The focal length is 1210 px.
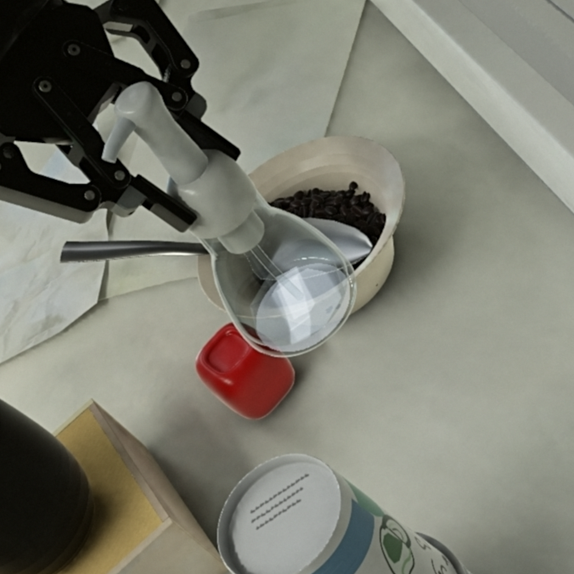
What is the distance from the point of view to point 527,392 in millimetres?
690

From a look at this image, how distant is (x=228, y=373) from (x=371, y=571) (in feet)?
0.875

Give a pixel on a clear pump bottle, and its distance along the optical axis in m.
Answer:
[253,271], 0.654 m

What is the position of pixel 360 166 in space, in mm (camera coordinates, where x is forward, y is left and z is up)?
(810, -49, 80)

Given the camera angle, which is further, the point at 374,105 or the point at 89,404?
the point at 374,105

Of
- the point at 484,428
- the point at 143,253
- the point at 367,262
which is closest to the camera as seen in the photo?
the point at 484,428

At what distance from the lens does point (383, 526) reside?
1.695ft

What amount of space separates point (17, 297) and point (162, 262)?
0.141 m

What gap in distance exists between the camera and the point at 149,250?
82.5 cm

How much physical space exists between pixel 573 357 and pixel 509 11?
19.8cm

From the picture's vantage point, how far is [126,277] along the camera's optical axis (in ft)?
3.055

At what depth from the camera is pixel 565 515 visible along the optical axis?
0.633 m

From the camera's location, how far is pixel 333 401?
758 millimetres

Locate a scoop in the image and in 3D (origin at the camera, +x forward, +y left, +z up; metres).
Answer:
(104, 253), at (0.836, 0.125, 0.023)

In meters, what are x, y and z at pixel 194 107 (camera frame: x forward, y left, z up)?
(0.638, 0.049, 0.095)

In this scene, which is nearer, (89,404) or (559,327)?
(559,327)

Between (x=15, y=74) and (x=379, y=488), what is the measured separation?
1.008 ft

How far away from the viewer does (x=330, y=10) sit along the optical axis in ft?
3.317

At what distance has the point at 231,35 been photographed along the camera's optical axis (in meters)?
1.061
